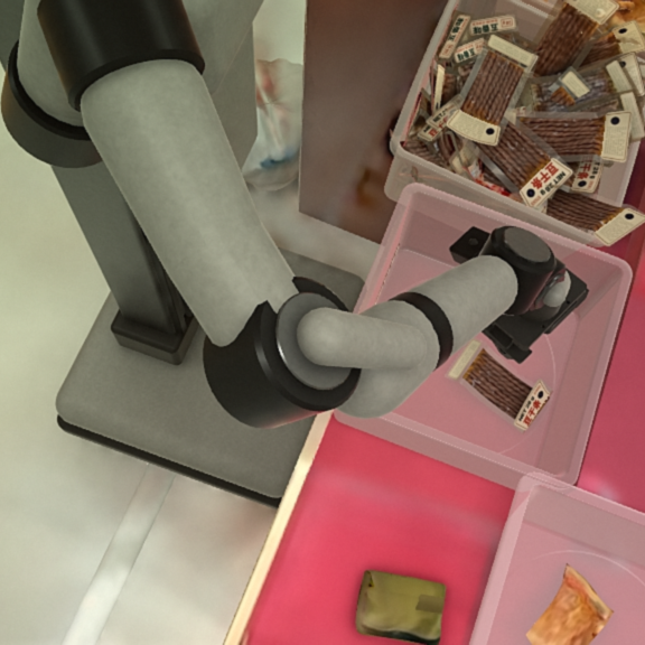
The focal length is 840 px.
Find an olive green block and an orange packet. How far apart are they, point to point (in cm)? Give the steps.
Olive green block: pixel (398, 605), depth ≈ 95.8 cm
Orange packet: pixel (581, 608), depth ≈ 97.4 cm
Difference in the image plane ≈ 21.4 cm
Depth difference = 97.4 - 95.8 = 1.6 cm
Total distance = √(difference in the image plane² + depth difference²) = √(21.4² + 1.6²) = 21.5 cm
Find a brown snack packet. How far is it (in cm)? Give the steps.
Pixel: (495, 68)
Edge pixels: (467, 78), (517, 102)
Size in pixels = √((517 - 467)² + (102 - 78)²) = 55 px
Physical size ≈ 7.2 cm
Depth = focal length × physical size / size in pixels = 840 × 7.2 / 55 = 110.0 cm
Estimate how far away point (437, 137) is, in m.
1.050
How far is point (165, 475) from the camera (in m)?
1.677
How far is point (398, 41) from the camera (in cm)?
130.5
